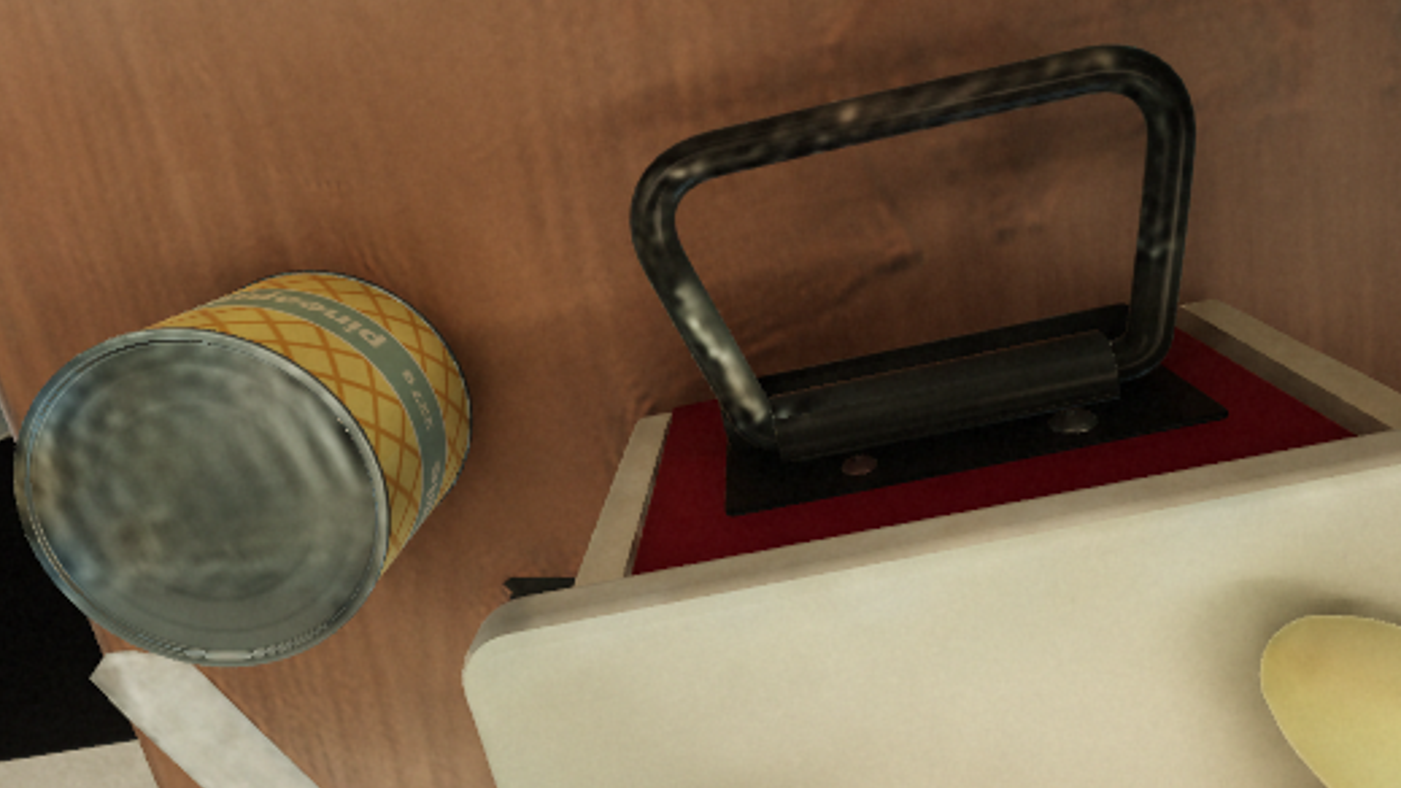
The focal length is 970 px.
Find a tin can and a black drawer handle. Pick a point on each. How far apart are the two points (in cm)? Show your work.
Tin can: pixel (263, 419), depth ≈ 17.0 cm
Black drawer handle: pixel (862, 414), depth ≈ 17.1 cm
Difference across the image ≈ 10.6 cm
Depth difference = 17.1 - 17.0 = 0.1 cm
Distance = √(difference across the image² + depth difference²) = √(10.6² + 0.1²) = 10.6 cm
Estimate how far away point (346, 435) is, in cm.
17.1
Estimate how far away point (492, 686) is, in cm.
12.6
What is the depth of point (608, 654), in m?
0.125
